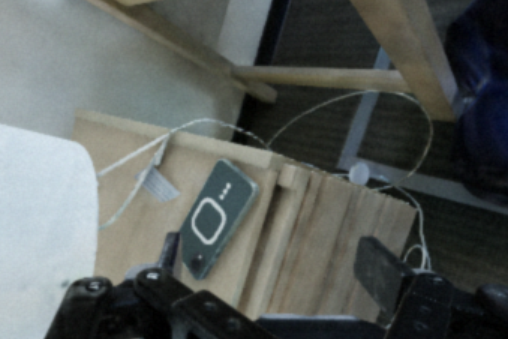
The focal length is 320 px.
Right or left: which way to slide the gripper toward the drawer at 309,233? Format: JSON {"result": "right"}
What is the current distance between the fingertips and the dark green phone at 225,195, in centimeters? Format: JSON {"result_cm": 21.4}
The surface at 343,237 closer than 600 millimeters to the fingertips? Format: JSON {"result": true}
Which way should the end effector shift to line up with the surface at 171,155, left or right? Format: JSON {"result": "left"}
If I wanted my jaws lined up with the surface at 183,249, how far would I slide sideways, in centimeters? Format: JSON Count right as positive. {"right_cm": -6.6}
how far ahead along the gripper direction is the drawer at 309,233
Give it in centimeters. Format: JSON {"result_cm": 23.6}
